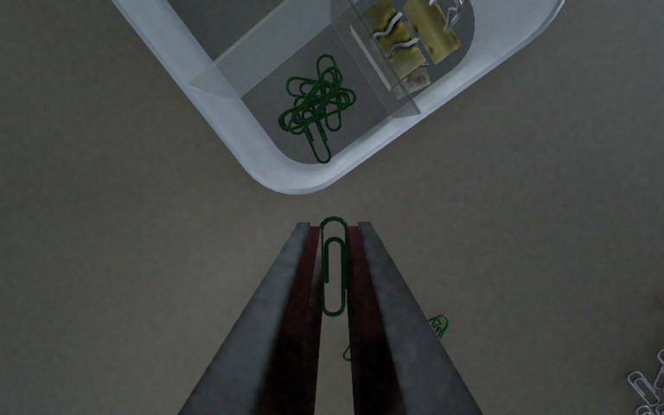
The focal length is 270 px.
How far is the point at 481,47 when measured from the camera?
0.107 m

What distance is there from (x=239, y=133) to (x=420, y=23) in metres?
0.080

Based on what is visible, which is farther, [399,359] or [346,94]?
[346,94]

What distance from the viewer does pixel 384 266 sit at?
1.85 inches

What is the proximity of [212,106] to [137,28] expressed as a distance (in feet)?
0.087

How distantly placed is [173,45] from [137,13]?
1.2 cm

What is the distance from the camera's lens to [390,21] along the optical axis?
9.4 centimetres

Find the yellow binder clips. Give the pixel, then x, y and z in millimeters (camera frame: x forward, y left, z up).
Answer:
[423,11], at (97, -33, 71)

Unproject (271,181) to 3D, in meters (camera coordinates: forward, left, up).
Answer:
(0.089, 0.020, 0.009)

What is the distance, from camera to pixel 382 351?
32 mm

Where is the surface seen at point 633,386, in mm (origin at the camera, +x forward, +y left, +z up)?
(150, -169, -100)

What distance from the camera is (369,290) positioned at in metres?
0.041

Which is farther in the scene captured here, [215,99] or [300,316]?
[215,99]

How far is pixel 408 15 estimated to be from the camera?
10.4 centimetres

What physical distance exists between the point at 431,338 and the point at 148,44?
3.96 inches

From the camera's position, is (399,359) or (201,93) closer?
(399,359)

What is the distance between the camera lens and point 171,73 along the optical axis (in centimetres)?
7.9

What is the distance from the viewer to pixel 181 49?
0.315ft
